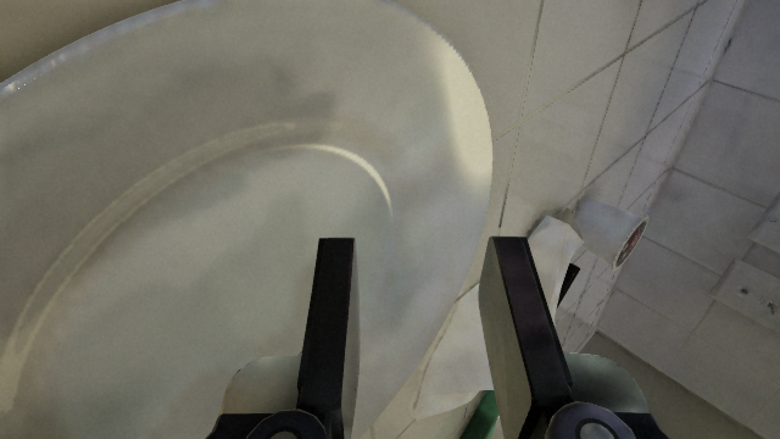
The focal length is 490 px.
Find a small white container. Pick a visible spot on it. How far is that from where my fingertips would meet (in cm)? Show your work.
Where the fingertips would meet: pixel (422, 267), depth ≈ 10.7 cm
Small white container: pixel (605, 227), depth ≈ 37.2 cm
Ahead = object depth − fingertip depth = 37.2 − 10.7 = 26.5 cm
Right of the fingertips ≈ 15.6 cm
Down from the fingertips ≈ -0.4 cm
Straight-line distance = √(ahead² + right² + down²) = √(26.5² + 15.6² + (-0.4)²) = 30.8 cm
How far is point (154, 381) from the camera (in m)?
0.145
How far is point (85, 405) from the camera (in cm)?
13.1
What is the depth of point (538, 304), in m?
0.086
